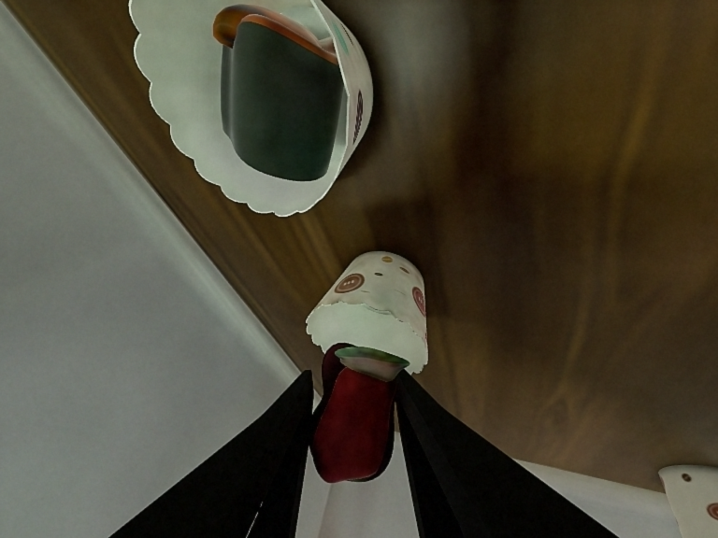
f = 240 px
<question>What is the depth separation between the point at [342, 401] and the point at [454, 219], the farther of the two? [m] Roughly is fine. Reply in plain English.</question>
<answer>Depth difference is 0.02 m.</answer>
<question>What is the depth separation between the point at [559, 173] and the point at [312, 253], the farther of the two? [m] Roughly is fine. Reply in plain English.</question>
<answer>Depth difference is 0.06 m.</answer>
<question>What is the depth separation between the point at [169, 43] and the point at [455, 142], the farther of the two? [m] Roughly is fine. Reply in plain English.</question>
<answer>Depth difference is 0.03 m.</answer>
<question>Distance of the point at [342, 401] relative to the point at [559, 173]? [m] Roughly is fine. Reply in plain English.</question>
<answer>0.12 m or so.</answer>
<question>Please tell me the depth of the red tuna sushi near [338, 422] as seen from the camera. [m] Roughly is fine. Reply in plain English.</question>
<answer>About 0.09 m.</answer>
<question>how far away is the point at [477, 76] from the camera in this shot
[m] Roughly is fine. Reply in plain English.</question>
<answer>Approximately 0.08 m.</answer>
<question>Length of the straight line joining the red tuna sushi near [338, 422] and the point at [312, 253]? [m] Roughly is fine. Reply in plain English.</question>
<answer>0.10 m</answer>
